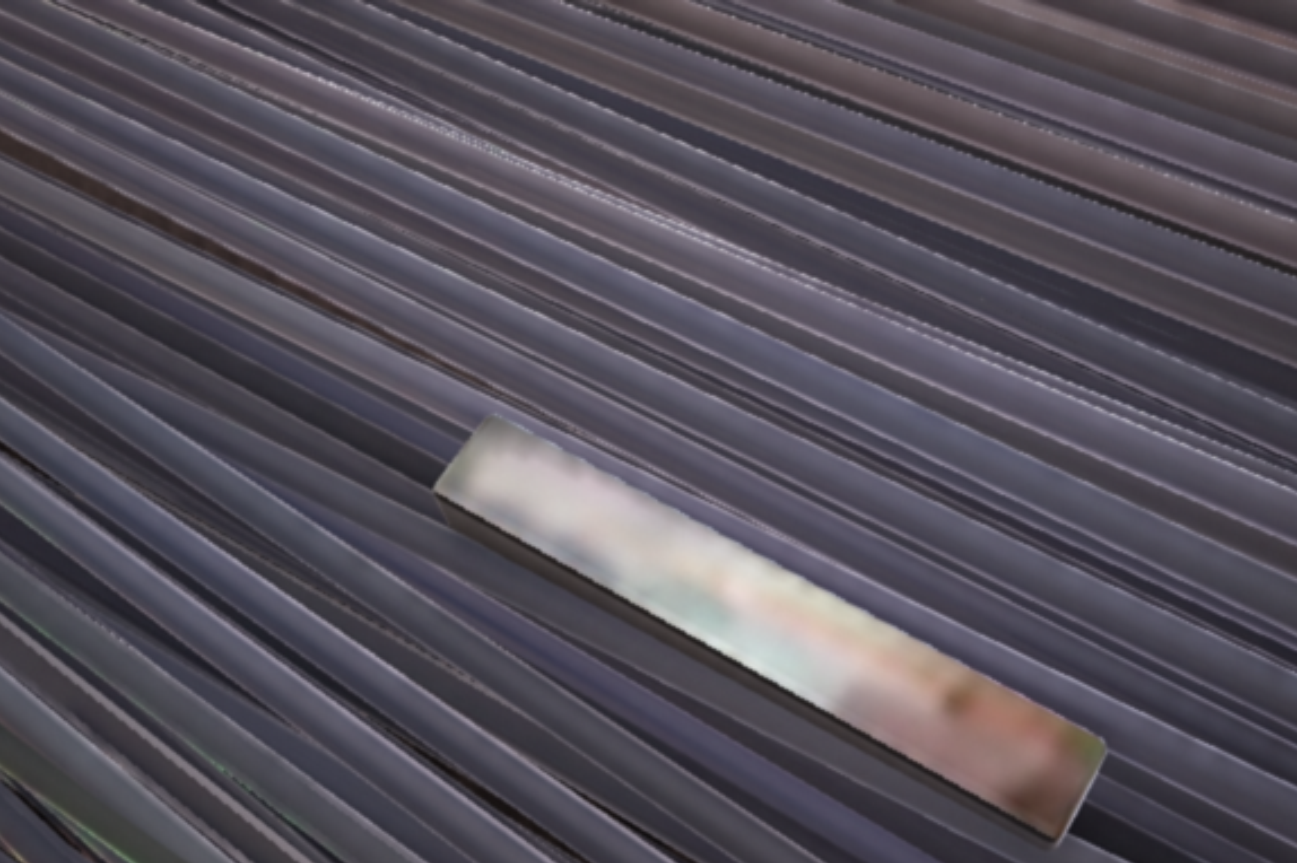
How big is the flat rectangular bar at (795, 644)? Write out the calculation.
Physical size: about 16.9 cm
Edge pixels: (453, 460), (1082, 799)
Apparent size = sqrt((1082 - 453)^2 + (799 - 460)^2) = 715 px
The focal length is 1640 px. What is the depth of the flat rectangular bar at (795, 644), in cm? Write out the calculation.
Depth = focal length * physical size / apparent size = 1640 * 16.9 / 715 = 38.8 cm
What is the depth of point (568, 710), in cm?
39.0
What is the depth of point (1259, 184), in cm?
44.5
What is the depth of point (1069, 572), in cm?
38.3
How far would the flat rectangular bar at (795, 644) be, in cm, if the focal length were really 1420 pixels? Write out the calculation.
Depth = focal length * physical size / apparent size = 1420 * 16.9 / 715 = 33.6 cm
